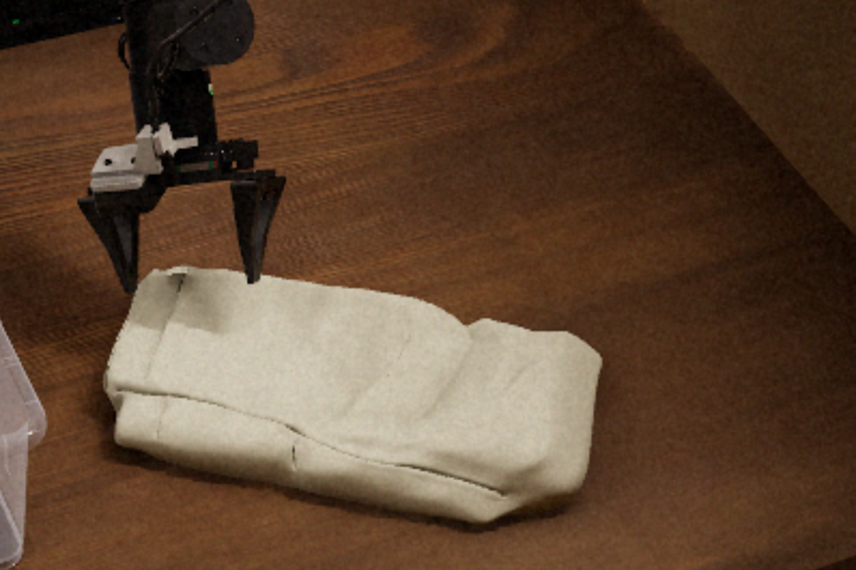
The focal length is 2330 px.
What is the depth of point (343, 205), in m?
1.861
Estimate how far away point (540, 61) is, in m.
2.007
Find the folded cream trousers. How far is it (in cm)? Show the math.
Position in the image: (392, 420)
Endpoints: (114, 345), (591, 442)
Size in the image = sqrt((591 - 114)**2 + (442 - 345)**2) = 487 px
Physical size ~ 34.8 cm
Depth = focal length * physical size / size in the image = 2330 * 34.8 / 487 = 166.5 cm
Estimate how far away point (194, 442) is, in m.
1.629
